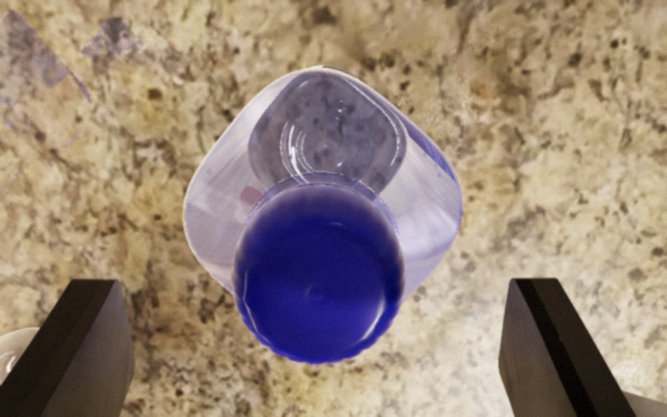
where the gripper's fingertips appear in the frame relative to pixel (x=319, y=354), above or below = above
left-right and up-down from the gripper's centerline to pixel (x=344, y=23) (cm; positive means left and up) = [-0.7, 1.6]
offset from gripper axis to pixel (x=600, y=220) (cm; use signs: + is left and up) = [-13.1, -7.1]
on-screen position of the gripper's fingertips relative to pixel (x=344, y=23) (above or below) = below
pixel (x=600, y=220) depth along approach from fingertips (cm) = 15.8
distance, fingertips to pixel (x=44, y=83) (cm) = 21.5
